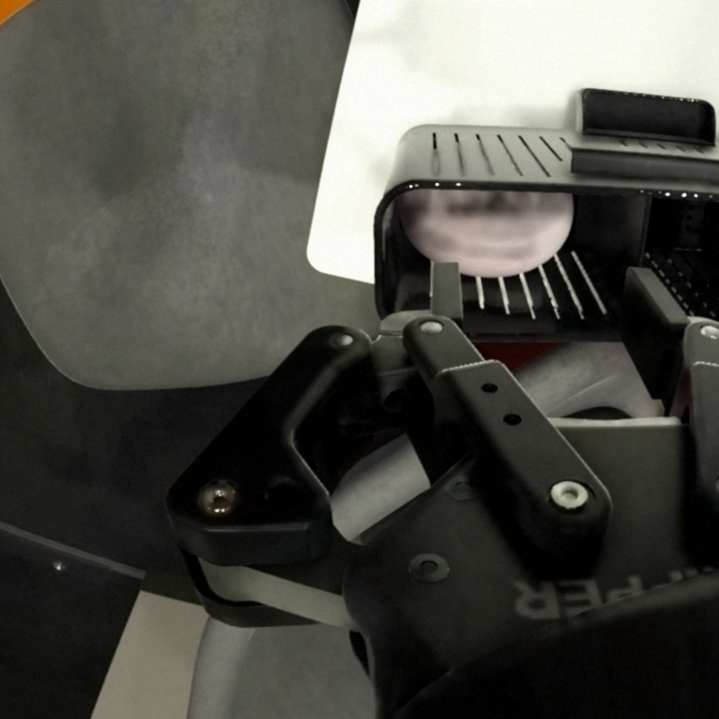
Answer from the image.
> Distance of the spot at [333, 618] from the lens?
0.082 metres
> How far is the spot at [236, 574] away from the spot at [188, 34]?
0.556 metres
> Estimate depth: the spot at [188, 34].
0.496 metres
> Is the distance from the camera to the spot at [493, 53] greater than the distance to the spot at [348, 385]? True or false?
true
